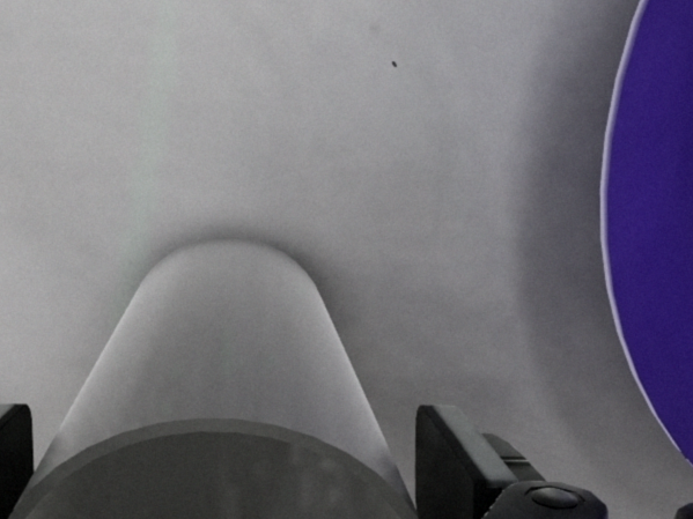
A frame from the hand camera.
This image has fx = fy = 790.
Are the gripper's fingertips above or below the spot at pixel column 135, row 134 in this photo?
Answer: below
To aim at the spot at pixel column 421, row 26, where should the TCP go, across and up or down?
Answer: 4.5 cm right, 8.5 cm up
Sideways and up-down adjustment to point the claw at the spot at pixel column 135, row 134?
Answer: 2.2 cm left, 6.1 cm up
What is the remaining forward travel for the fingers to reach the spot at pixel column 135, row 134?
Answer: approximately 5.0 cm
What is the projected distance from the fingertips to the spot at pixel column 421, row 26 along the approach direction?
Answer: approximately 4.5 cm
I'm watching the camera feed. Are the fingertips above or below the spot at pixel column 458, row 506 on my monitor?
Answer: above
